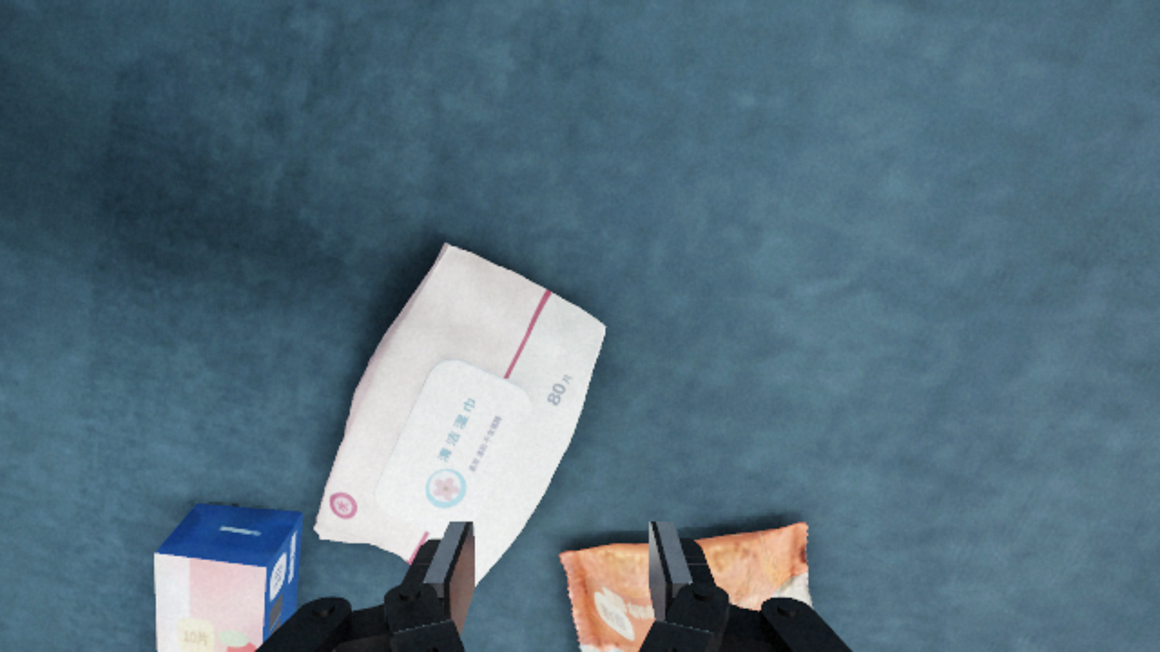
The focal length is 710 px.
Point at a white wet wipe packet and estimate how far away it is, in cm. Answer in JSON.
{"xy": [434, 399], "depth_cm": 34.0}
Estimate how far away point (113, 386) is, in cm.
36.4
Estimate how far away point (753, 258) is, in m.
0.350
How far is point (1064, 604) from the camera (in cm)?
41.3
